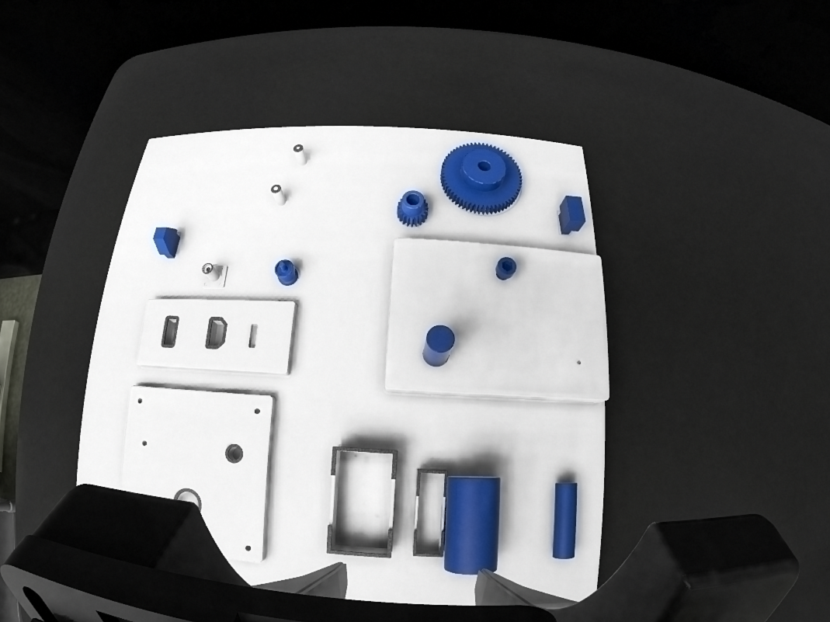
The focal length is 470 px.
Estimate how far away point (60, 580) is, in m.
0.04
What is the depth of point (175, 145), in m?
0.35
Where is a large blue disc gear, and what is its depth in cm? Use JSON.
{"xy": [488, 182], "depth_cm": 31.7}
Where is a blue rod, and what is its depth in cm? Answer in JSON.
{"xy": [443, 342], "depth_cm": 26.3}
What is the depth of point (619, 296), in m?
0.33
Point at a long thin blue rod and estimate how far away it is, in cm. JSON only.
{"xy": [562, 519], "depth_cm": 27.8}
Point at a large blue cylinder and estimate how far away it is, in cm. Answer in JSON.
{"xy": [464, 540], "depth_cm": 25.9}
